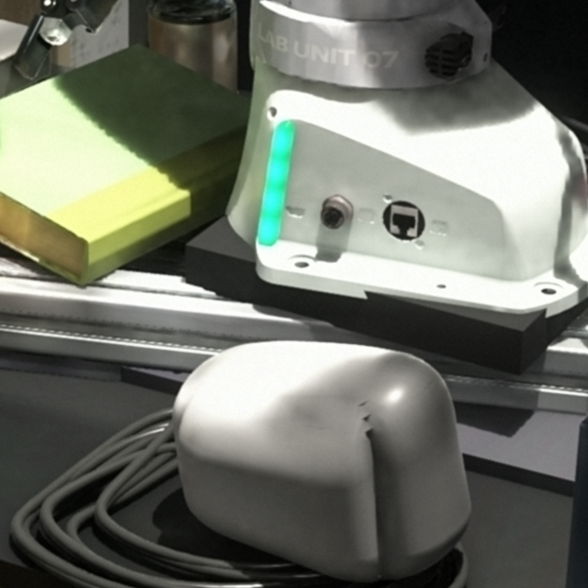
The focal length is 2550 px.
Prompt: width check, the white rounded block at pixel <267, 472> vs 0.29 m: is it wider
Response: no

Prompt: From this vantage point, how far off is the white rounded block at pixel <267, 472>? [m]
Response: About 1.21 m from the camera.

Prompt: depth from camera for the green book
[m]
Response: Approximately 1.52 m.

